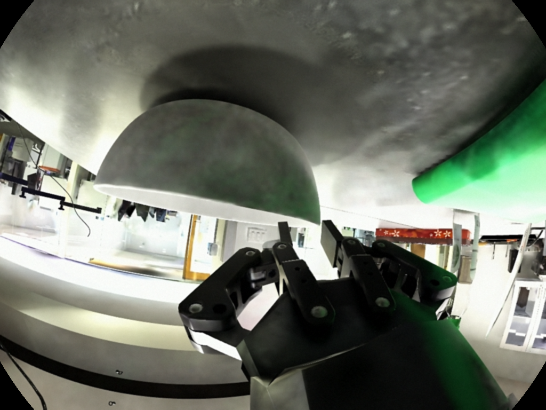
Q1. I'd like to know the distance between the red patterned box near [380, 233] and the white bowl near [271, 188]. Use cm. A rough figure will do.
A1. 90 cm

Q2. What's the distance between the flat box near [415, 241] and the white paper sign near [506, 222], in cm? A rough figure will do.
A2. 41 cm

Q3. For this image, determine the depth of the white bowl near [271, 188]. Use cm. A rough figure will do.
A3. 9 cm

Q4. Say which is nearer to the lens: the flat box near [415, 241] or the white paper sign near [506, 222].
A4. The white paper sign

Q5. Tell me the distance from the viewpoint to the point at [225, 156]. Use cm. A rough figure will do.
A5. 9 cm

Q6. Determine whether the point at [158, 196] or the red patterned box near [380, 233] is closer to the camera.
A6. The point at [158, 196]

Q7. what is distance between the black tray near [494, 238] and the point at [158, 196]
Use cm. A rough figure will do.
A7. 117 cm

